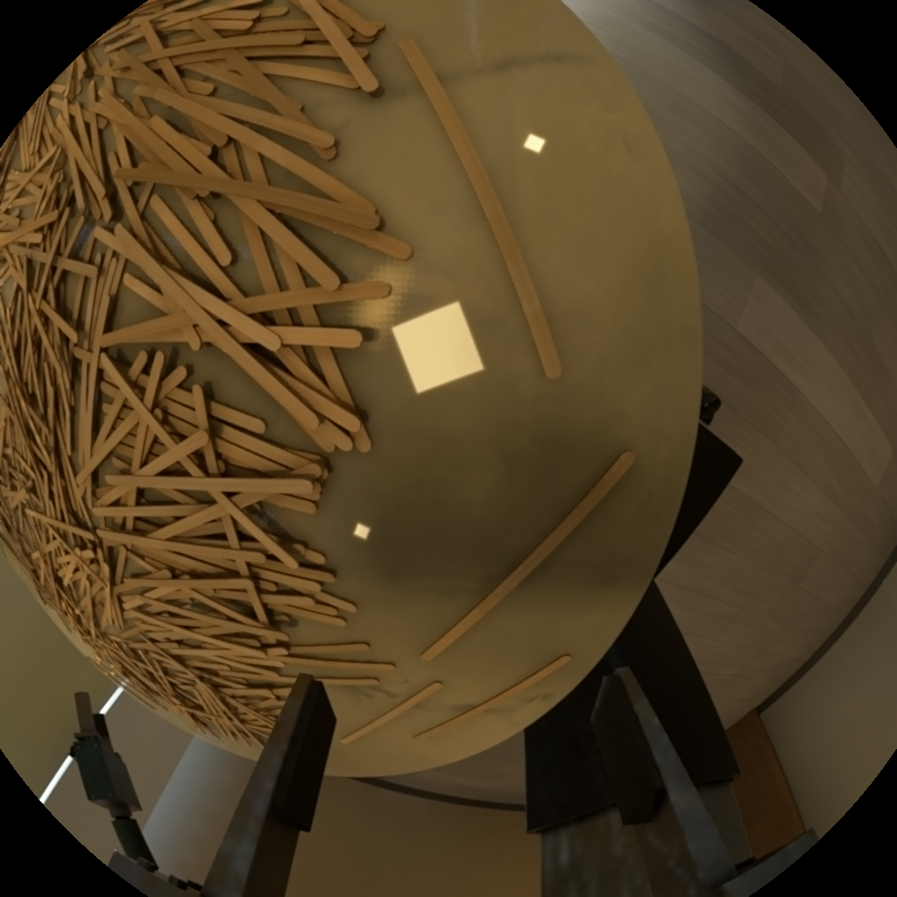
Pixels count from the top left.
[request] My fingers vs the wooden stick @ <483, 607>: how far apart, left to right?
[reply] 10 millimetres to the right.
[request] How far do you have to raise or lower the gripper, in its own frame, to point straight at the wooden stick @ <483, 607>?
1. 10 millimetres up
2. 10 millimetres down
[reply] 2
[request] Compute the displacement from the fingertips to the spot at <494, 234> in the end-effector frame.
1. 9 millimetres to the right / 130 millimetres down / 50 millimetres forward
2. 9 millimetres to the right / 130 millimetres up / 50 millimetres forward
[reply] 2
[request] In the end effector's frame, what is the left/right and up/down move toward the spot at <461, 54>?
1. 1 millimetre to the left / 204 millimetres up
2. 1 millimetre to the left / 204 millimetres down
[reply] 1
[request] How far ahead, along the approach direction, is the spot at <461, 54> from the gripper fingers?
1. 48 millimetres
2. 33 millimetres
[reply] 1
